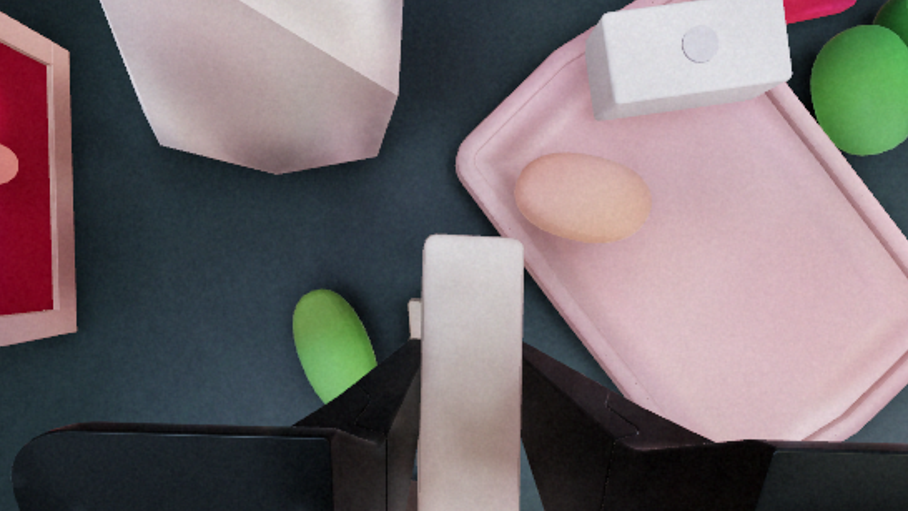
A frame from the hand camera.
the green ellipsoid located at column 883, row 69 lateral position vs fingertips: 18.9 cm to the right.
camera range to the white block located at column 685, row 37: 15.9 cm.
Image up/down needed from the gripper's centerline for the green ellipsoid located at column 883, row 69: Up.
sensor-to-green ellipsoid located at column 883, row 69 distance: 16.2 cm.
EE-frame vertical error the peach egg located at column 611, row 213: 3.4 cm up.
TCP to the peach egg located at column 611, row 213 along tool axis: 5.5 cm.
